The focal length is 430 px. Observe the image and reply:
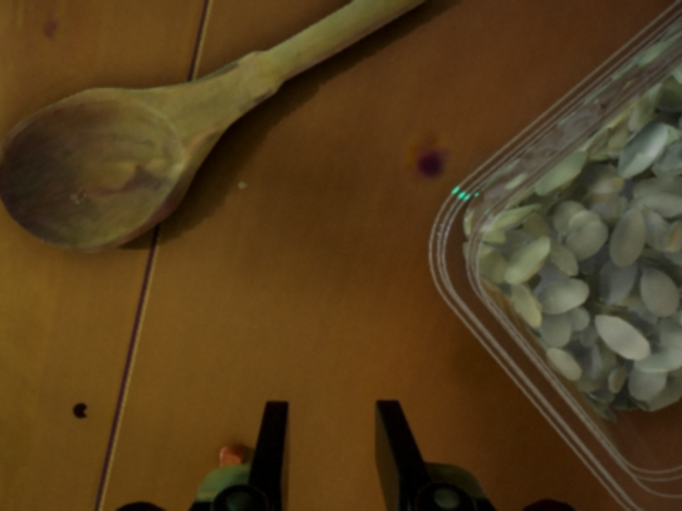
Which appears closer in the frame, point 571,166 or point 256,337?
point 571,166

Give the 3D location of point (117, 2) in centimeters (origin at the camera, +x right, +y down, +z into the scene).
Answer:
(-8.6, -9.7, 16.0)

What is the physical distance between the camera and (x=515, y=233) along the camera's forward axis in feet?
0.537

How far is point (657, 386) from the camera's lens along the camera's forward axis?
16.1 cm

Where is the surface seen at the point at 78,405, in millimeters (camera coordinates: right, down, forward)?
(-124, 71, 197)

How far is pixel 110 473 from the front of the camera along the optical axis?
0.207 meters

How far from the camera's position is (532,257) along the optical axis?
14.3 centimetres

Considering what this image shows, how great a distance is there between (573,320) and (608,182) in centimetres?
4.9

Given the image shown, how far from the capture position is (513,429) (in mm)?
220

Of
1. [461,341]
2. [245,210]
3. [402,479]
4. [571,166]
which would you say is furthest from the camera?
[461,341]

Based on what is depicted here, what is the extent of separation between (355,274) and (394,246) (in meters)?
0.021

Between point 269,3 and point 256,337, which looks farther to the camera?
point 256,337

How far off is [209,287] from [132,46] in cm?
10.2

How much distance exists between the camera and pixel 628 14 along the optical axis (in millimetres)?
179

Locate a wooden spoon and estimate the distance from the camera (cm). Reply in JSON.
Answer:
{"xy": [84, 163], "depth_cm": 16.4}

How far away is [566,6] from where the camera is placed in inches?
6.93

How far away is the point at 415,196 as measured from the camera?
188 mm

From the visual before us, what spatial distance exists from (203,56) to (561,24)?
0.465 ft
